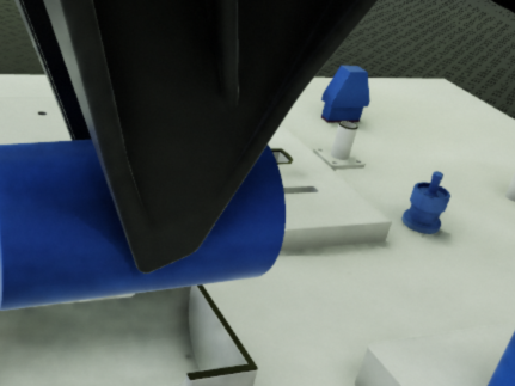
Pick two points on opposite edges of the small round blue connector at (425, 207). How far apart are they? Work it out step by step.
Physical size ≈ 2.4 cm
Edges: (418, 231), (438, 170)
Size in the image = √((438 − 418)² + (231 − 170)²) = 64 px
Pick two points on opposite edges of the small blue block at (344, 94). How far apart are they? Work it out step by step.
Physical size ≈ 2.2 cm
Edges: (322, 94), (368, 94)
Size in the image = 368 − 322 = 46 px
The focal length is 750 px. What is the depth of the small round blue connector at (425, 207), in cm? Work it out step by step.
Distance = focal length × physical size / size in the image = 750 × 2.4 / 64 = 28.1 cm
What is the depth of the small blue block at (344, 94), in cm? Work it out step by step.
Distance = focal length × physical size / size in the image = 750 × 2.2 / 46 = 35.9 cm
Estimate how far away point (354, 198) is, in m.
0.283
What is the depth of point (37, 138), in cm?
28.8
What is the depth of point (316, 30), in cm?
12.3
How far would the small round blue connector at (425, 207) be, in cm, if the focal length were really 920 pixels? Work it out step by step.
Distance = focal length × physical size / size in the image = 920 × 2.4 / 64 = 34.5 cm
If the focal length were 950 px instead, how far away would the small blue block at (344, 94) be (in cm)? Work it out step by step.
Distance = focal length × physical size / size in the image = 950 × 2.2 / 46 = 45.4 cm
